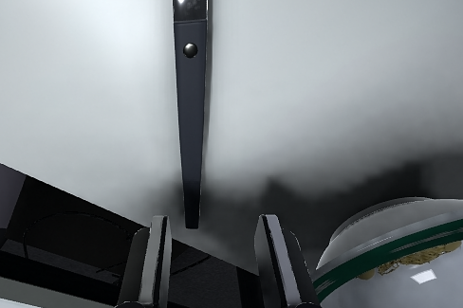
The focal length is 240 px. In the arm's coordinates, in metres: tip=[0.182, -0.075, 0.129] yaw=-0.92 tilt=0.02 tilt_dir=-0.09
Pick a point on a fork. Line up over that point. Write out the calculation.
Fork: at (194, 79)
Spot straight below the gripper: (209, 177)
Error right in the image ≈ -0.007 m
Error up in the image ≈ 0.057 m
Image right, in the arm's axes = (cos(yaw), sin(yaw)) = (cos(-0.92), sin(-0.92)) = (0.606, -0.796)
Image up, in the arm's axes = (-sin(yaw), cos(yaw)) = (0.796, 0.606)
Move = error right * image right + error up * image up = -0.007 * (0.606, -0.796) + 0.057 * (0.796, 0.606) = (0.041, 0.040) m
Goal = tip + move = (0.182, -0.075) + (0.041, 0.040) = (0.223, -0.035) m
Distance to move = sqrt(0.041^2 + 0.040^2) = 0.057 m
Already lined up (within 0.02 m)? 0.057 >= 0.02, so no
